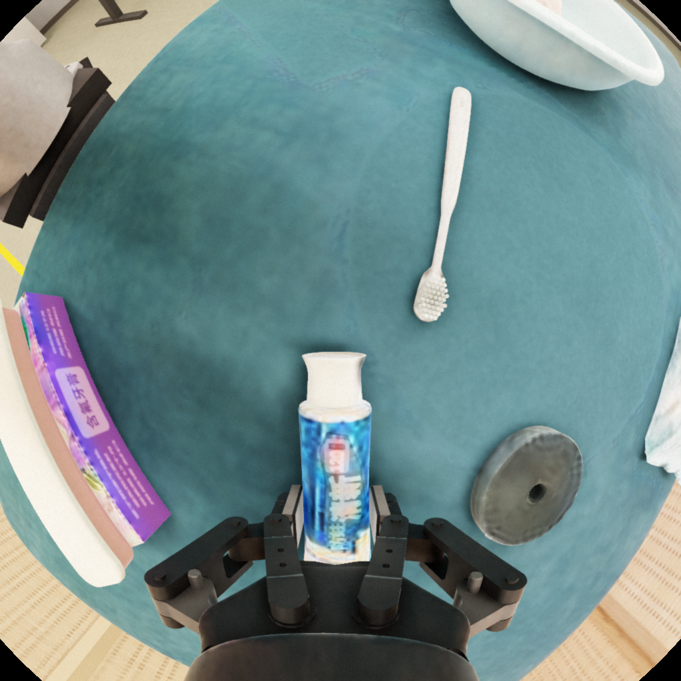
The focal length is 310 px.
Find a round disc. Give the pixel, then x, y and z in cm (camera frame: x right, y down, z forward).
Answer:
[514,503], at (11.1, 10.4, 15.9)

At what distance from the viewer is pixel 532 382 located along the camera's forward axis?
17.6 cm

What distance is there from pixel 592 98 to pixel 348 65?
25.9cm

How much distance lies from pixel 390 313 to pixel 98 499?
217 millimetres

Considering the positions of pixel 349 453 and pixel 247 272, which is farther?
pixel 247 272

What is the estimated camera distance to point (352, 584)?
3.30 inches

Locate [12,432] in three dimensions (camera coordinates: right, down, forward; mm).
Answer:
(-201, 56, 108)

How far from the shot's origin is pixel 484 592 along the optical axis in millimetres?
77

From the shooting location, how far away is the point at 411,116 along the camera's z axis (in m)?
0.17

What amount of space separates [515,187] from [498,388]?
0.454 feet

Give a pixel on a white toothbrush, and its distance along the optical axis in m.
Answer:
(434, 289), 0.164 m

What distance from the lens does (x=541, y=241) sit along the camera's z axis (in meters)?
0.18

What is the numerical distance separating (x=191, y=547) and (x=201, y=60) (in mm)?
341

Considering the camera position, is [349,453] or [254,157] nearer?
[349,453]

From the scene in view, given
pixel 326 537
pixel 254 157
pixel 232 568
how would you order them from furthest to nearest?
pixel 254 157 > pixel 326 537 > pixel 232 568

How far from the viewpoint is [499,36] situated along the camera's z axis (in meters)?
0.15

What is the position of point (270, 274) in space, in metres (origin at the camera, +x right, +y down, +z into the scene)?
(-0.041, -0.038, 0.175)

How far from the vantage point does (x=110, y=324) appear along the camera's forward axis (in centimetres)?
17.5

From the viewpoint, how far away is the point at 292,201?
0.17 meters
